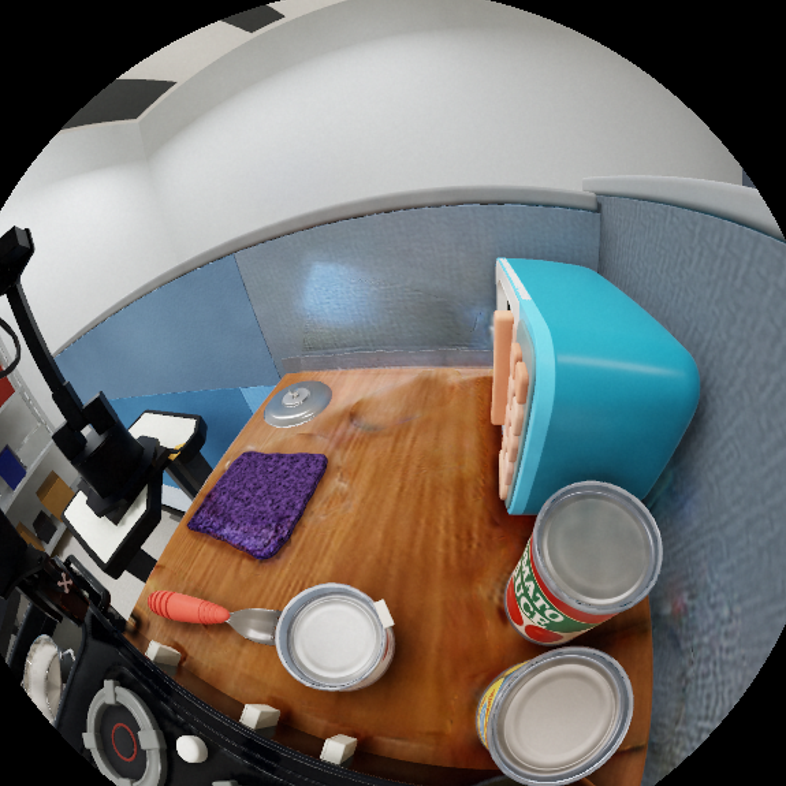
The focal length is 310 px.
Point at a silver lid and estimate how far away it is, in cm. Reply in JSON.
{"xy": [285, 402], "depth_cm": 36.1}
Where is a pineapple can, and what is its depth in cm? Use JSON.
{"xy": [565, 715], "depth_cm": 7.5}
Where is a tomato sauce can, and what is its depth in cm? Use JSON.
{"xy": [611, 562], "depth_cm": 9.9}
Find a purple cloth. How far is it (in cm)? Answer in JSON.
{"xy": [275, 491], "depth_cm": 26.3}
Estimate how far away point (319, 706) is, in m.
0.131
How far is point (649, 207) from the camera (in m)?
0.117
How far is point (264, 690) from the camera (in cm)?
13.9
